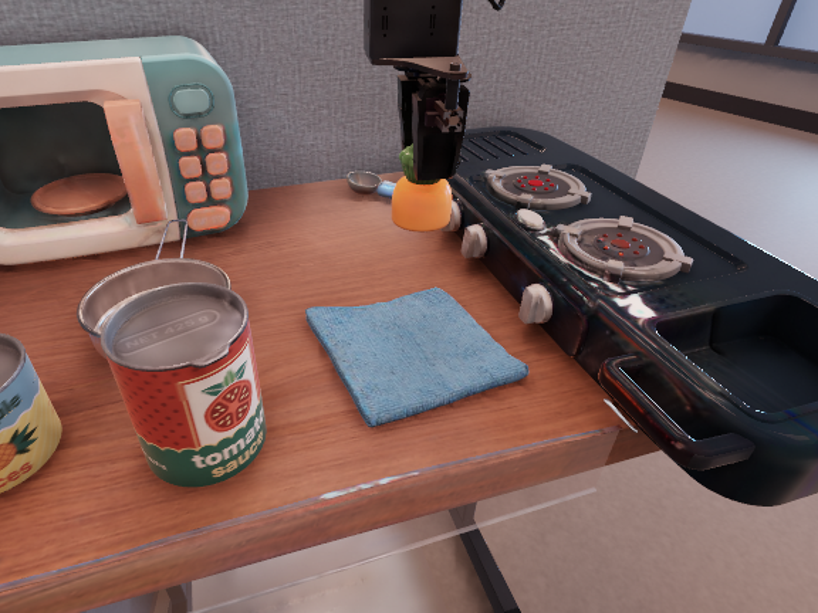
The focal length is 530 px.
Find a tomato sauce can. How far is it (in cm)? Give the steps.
Position in the image: (230, 415)
Opposite edges: (140, 442), (262, 408)
Size in the image = √((262 − 140)² + (442 − 408)²) = 127 px
Physical size ≈ 6.0 cm
Depth = focal length × physical size ÷ size in the image = 530 × 6.0 ÷ 127 = 25.0 cm
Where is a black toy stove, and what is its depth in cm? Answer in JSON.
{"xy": [733, 365], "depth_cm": 31.5}
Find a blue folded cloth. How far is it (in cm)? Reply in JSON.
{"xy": [412, 352], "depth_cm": 33.4}
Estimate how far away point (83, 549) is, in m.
0.240
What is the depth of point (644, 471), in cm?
111.8
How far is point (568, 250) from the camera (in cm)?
36.2
